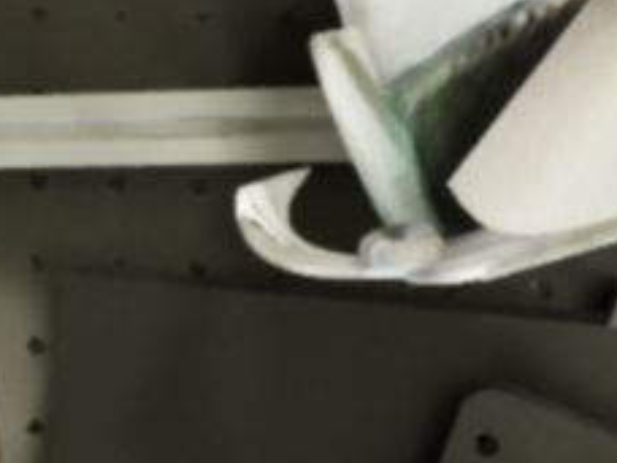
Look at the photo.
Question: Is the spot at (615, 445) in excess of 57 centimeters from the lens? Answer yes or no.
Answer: no

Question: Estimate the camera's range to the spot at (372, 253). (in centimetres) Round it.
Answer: About 25 centimeters.

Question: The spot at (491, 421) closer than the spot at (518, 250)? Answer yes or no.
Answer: no

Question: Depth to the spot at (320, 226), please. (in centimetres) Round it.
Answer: The camera is 40 centimeters from the spot at (320, 226).

